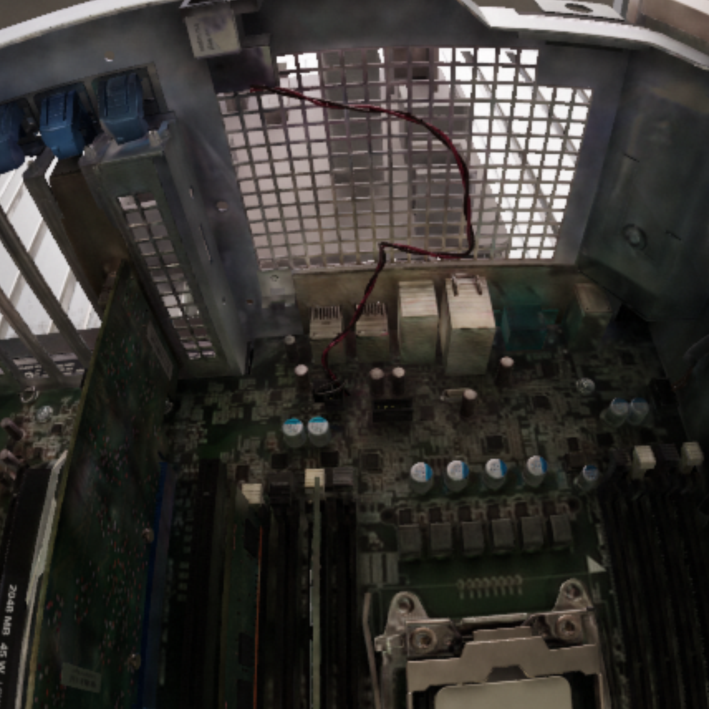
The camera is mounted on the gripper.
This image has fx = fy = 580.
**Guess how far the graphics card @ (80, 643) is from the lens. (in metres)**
0.123 m

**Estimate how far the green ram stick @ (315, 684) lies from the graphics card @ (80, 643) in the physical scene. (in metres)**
0.062 m

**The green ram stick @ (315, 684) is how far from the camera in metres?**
0.131 m

